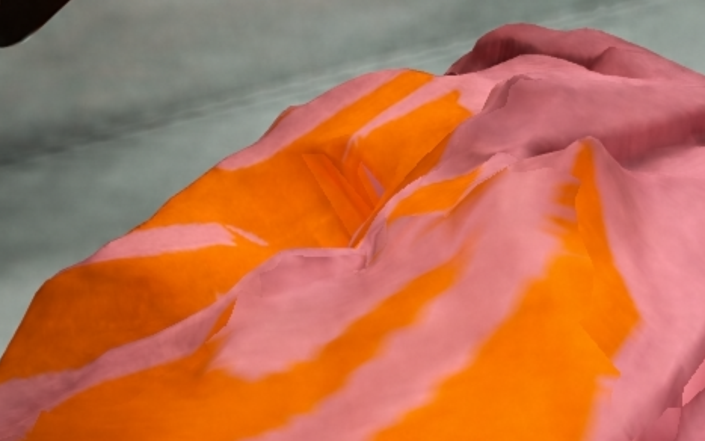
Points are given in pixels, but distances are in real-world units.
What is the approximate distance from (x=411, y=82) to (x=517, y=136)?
3.8 cm

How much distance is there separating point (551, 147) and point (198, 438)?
61mm

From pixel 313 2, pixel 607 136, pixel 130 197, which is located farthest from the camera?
pixel 313 2

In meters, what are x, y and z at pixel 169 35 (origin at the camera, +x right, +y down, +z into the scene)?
(-0.044, -0.045, 0.256)

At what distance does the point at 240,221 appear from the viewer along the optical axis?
181mm

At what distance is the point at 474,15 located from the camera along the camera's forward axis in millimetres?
267

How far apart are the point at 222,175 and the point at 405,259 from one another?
65mm

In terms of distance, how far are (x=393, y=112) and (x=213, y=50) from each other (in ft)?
0.322

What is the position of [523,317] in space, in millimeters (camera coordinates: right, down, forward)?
(18, 11, 110)

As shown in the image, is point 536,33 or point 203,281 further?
point 536,33

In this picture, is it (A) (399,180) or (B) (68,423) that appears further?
(A) (399,180)

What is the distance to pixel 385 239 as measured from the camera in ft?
0.463

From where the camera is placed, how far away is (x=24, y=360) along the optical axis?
15.3cm

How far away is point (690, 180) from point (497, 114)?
0.033m

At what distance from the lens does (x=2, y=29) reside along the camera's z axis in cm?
15.1

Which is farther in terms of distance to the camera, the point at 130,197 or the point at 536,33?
the point at 130,197

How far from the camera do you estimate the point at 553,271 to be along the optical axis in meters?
0.111

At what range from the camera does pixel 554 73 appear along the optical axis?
0.152 metres

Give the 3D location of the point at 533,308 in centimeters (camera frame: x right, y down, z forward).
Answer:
(2.0, 1.0, 11.0)

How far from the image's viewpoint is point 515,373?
10.9cm

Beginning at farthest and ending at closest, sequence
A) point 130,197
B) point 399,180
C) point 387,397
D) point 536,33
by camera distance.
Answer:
1. point 130,197
2. point 536,33
3. point 399,180
4. point 387,397

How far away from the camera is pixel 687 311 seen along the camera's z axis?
4.37 inches
